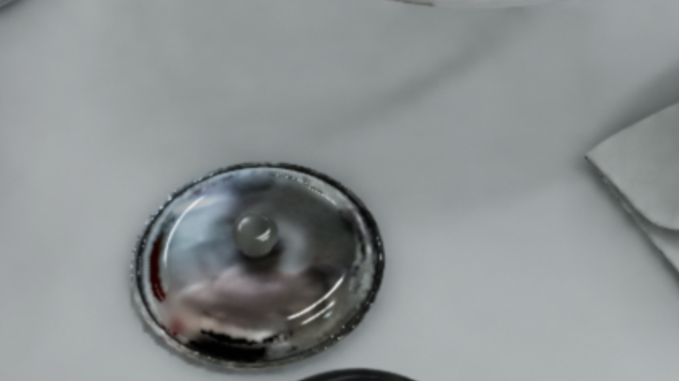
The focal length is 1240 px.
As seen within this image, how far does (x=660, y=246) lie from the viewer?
484 millimetres

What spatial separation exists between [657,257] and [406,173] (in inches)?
4.26

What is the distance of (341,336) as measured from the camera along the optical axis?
46.3 centimetres

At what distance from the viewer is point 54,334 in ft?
1.55

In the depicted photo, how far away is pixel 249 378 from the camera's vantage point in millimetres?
459

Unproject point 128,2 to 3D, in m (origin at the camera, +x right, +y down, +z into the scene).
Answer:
(-0.096, -0.086, 0.584)

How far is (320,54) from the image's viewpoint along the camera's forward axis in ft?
1.84

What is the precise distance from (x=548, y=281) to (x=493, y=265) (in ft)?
0.07

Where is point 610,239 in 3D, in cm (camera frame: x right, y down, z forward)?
(10.9, 2.0, 49.3)

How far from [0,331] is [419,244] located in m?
0.16

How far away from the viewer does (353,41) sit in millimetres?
565

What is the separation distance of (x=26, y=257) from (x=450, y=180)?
17.2 cm

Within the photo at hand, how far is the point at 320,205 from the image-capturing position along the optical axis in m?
0.49

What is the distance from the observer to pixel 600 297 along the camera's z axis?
18.73 inches

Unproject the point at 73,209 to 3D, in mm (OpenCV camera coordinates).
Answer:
(-106, 8, 510)

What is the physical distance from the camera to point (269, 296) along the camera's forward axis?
1.522 feet
